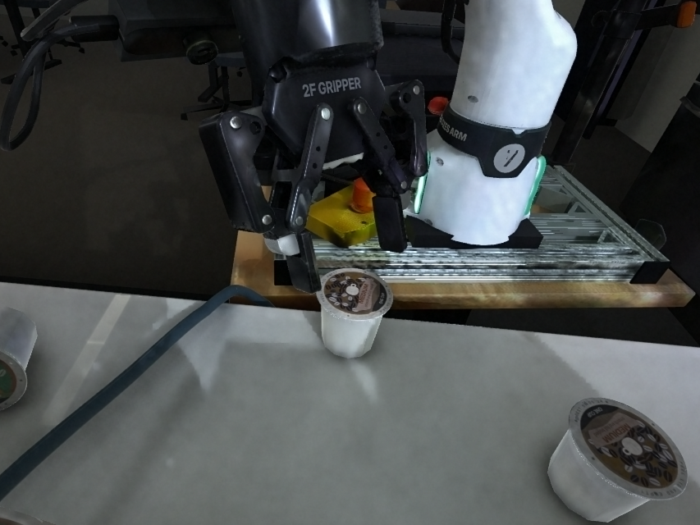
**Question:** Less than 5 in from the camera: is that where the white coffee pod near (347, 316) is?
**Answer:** No.

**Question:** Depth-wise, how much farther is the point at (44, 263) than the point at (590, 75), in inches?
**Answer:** 33.6 in.

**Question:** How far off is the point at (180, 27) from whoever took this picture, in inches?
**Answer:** 9.2 in.

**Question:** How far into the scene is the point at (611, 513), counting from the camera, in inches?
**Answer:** 8.2 in.

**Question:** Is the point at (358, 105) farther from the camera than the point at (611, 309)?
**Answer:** No.

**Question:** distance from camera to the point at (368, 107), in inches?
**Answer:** 9.0 in.

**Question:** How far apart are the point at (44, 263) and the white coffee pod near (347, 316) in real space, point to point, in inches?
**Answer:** 70.8 in.

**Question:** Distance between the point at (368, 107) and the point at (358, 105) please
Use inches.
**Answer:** 0.3 in.

